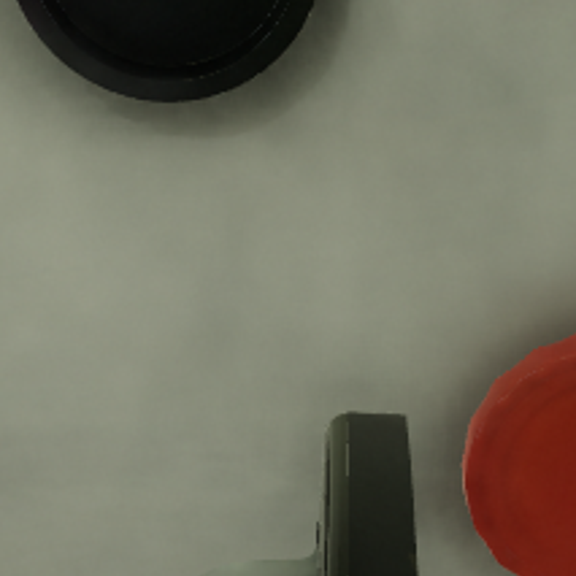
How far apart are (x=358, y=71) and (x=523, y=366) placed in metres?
0.037

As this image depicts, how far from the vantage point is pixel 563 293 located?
0.604ft

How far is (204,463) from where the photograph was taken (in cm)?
19.3

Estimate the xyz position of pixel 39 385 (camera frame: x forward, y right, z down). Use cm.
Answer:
(19.0, -2.8, 1.1)

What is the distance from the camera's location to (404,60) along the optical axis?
0.175 meters

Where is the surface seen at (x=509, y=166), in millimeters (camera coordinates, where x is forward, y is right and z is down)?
(179, 24, -13)

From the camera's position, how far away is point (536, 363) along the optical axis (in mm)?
182

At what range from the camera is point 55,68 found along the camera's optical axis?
0.176 m

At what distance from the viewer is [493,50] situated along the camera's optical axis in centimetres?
17.4

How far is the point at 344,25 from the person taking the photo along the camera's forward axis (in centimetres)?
17.4

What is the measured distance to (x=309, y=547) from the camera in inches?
7.74
